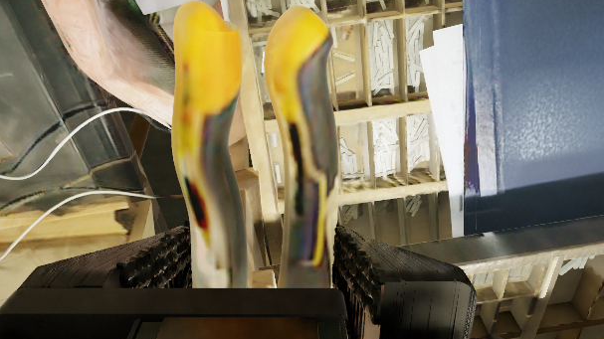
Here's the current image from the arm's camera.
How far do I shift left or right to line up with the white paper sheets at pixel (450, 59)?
right 171mm
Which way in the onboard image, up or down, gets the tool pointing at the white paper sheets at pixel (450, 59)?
up
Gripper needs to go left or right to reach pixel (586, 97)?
right
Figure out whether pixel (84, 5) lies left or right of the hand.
left
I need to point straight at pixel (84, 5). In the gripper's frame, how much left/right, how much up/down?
left 172mm and up 77mm
